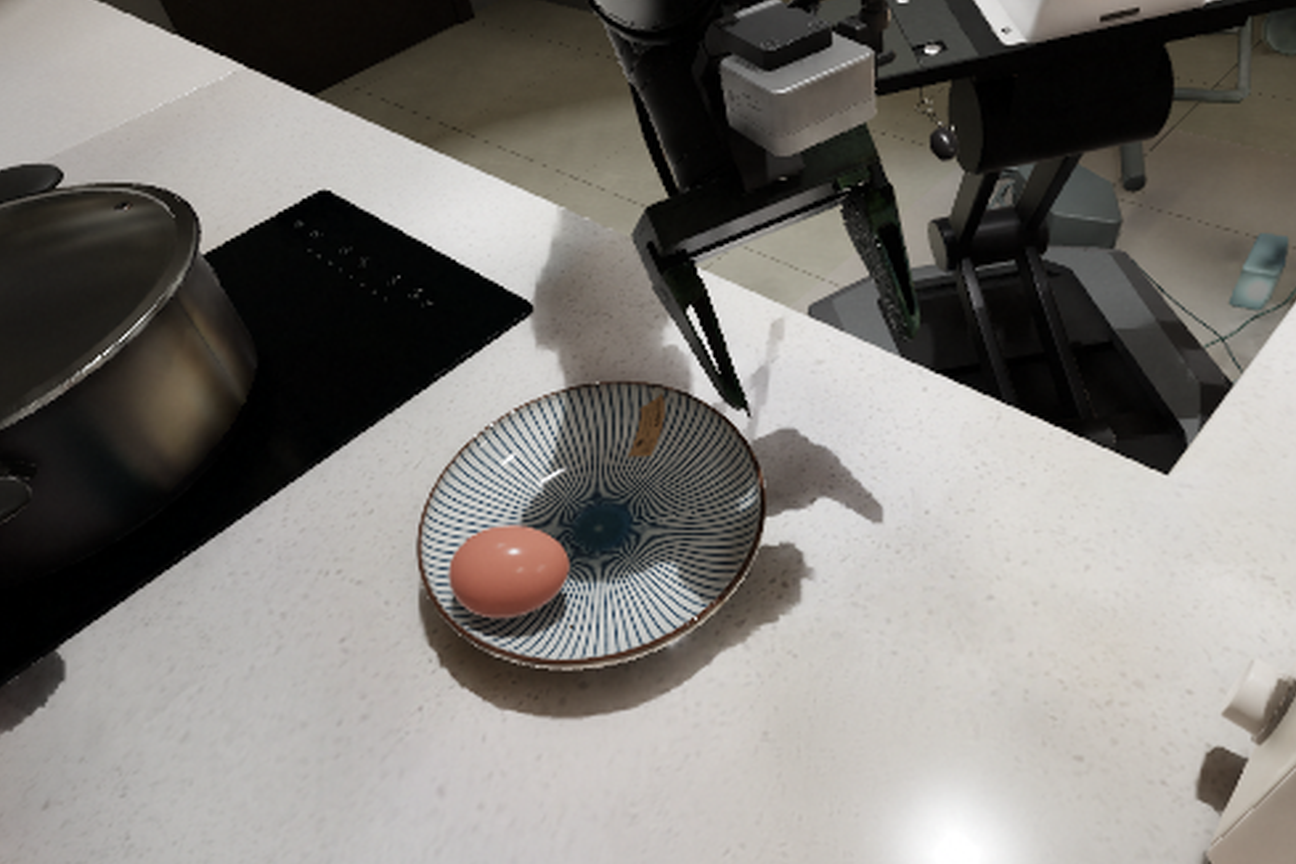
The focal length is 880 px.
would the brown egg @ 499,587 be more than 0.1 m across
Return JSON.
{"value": false}

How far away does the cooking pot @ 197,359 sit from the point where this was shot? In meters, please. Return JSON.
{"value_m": 0.524}

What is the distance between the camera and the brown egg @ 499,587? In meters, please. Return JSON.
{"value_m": 0.400}

